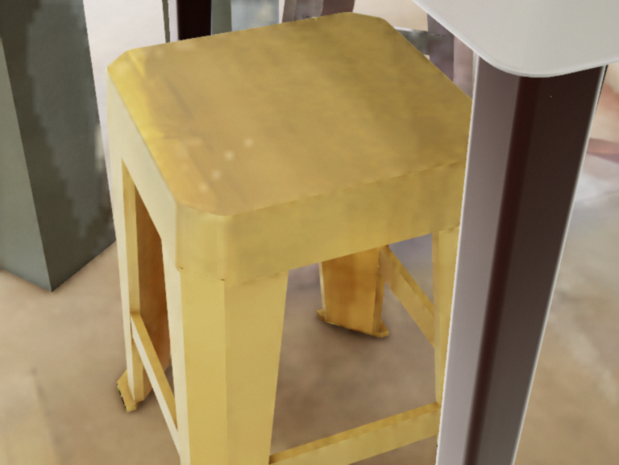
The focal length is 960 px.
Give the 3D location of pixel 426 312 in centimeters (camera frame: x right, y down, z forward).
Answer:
(13.4, 9.2, 110.2)

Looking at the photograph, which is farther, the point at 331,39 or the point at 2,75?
the point at 2,75

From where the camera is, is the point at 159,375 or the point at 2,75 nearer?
the point at 159,375

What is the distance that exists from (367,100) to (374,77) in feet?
0.144

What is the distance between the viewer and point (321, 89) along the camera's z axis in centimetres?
89.9

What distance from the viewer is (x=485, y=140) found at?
58.8 centimetres

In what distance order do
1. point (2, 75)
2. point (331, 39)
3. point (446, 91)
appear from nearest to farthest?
point (446, 91)
point (331, 39)
point (2, 75)

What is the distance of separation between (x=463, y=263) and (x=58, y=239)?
82.4 cm

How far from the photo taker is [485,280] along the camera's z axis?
0.628m

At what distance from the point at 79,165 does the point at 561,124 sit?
0.895m

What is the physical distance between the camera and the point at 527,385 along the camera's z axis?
2.265ft

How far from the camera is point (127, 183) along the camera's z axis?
0.959 m

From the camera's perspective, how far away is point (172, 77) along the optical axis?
913mm

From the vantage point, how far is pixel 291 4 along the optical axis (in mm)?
1711

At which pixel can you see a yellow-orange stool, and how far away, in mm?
(211,219), 745 mm

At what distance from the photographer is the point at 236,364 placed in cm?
83.0

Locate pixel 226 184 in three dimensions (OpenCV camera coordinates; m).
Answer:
(-0.067, -0.039, 0.774)

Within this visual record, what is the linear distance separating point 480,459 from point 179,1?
2.333ft
